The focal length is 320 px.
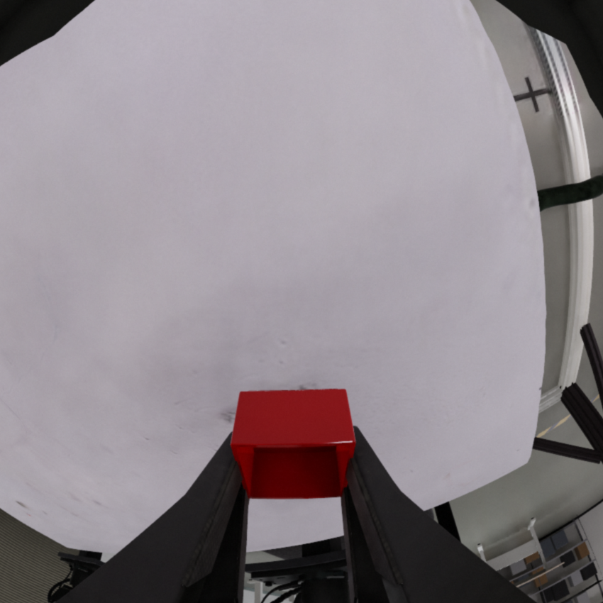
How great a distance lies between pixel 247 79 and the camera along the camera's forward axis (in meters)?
0.08

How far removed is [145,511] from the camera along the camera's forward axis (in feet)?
0.72

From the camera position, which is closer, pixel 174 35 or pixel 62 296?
pixel 174 35

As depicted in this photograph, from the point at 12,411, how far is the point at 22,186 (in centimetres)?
17.2

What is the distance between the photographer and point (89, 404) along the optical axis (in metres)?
0.14

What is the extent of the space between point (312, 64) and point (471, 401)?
0.18 m

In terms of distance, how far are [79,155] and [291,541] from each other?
349 millimetres

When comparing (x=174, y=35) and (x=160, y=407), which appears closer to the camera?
(x=174, y=35)

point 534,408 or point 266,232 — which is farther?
point 534,408

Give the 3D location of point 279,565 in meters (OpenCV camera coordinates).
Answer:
(-0.025, 0.345, 0.314)

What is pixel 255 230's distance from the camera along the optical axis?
104 mm

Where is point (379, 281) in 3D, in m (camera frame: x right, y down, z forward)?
(0.029, -0.007, 0.116)

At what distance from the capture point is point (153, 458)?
6.70 inches

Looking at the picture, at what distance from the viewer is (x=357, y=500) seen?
0.209ft

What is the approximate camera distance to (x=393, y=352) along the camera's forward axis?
0.13m

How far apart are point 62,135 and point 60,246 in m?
0.04

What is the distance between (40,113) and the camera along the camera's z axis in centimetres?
7.3

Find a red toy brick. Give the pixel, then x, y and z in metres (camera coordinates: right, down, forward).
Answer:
[303, 433], at (0.001, 0.033, 0.074)
